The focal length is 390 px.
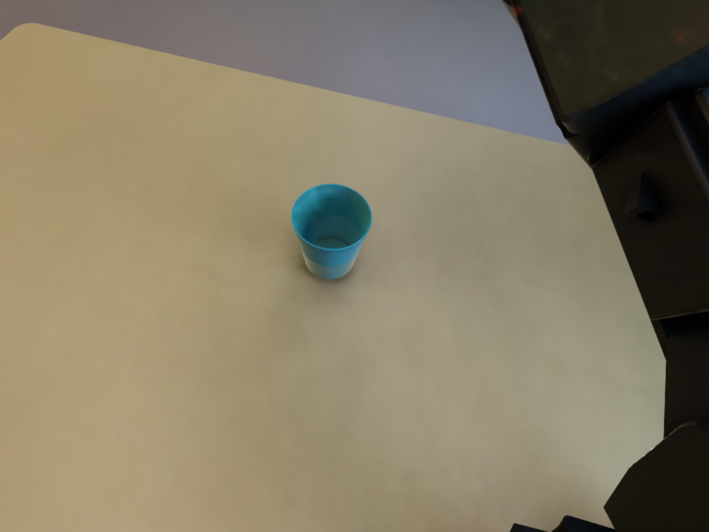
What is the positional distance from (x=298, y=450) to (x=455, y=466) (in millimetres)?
142

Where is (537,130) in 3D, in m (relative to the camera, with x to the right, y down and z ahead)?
(0.761, -0.564, 1.663)

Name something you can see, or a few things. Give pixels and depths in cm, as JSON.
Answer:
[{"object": "blue cup", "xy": [325, 227], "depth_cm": 41.7}]

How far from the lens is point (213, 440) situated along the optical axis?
34.9 centimetres

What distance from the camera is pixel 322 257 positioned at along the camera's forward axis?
1.230 ft

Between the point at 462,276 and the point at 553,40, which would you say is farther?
the point at 462,276

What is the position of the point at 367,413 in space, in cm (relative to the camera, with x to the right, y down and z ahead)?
(1.2, 14.0, 37.2)

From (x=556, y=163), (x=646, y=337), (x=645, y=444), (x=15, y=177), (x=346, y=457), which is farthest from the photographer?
(x=556, y=163)

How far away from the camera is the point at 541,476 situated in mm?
360

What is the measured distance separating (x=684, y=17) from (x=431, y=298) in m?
0.30

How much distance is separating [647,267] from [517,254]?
0.820ft

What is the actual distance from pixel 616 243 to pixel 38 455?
0.64 metres

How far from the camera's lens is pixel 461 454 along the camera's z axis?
36.2cm

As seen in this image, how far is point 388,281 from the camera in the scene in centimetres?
44.0

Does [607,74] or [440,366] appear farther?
[440,366]

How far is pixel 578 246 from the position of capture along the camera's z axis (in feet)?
1.59

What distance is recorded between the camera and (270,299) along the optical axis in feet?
1.37

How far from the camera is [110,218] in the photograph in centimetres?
44.8
